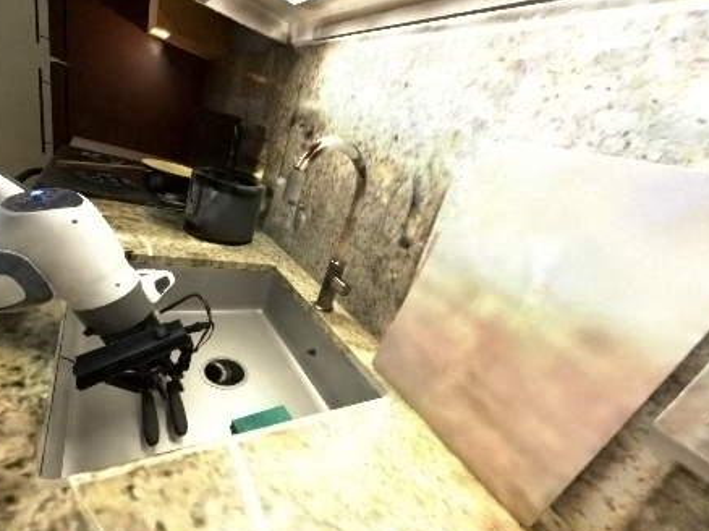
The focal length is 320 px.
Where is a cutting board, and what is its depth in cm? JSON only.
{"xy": [475, 352], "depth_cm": 45.0}
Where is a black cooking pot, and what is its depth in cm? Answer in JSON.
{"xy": [220, 214], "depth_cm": 87.5}
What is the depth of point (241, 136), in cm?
106.7
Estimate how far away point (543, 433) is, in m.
0.376
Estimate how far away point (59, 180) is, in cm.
94.5
